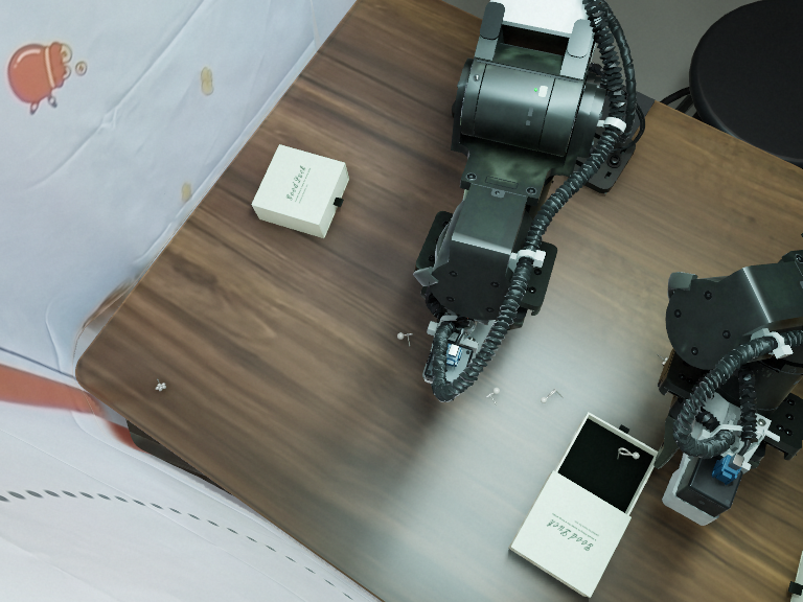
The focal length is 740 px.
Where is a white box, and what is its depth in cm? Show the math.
Pixel: (581, 479)
Edge pixels: (548, 573), (629, 428)
Size in the image = sqrt((629 - 548)^2 + (573 - 428)^2) = 166 px
Physical size: about 15.3 cm
Distance = focal length * physical size / size in the image = 740 * 15.3 / 166 = 68.2 cm
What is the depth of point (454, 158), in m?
0.822
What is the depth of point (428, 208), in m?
0.802
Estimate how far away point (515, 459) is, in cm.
70.4
